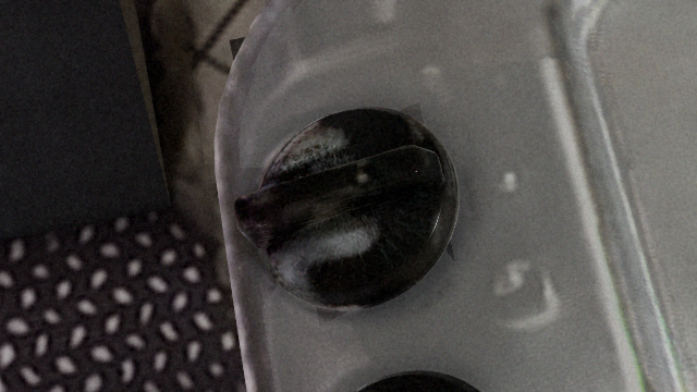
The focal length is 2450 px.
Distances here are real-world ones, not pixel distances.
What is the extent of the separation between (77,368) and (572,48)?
956mm

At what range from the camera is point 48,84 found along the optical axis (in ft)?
4.429

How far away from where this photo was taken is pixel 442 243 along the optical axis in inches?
20.16

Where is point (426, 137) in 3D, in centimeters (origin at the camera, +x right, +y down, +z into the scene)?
(1.7, -1.2, 52.0)

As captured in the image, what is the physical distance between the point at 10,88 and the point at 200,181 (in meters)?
0.202

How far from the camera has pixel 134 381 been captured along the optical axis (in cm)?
145.6

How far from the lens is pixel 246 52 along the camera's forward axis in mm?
550

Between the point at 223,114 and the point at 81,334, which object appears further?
the point at 81,334

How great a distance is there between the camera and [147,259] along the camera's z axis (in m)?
1.490

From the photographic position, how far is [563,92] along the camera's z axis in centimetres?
53.0

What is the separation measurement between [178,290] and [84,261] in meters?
0.061

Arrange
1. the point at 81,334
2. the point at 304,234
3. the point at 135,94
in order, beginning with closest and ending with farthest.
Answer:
the point at 304,234
the point at 135,94
the point at 81,334

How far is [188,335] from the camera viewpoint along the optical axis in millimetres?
1467

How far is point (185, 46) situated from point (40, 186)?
164mm

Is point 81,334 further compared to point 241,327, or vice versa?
point 81,334

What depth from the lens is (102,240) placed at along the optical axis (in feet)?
4.913

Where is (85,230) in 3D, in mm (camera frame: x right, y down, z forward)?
(-161, 21, 1501)
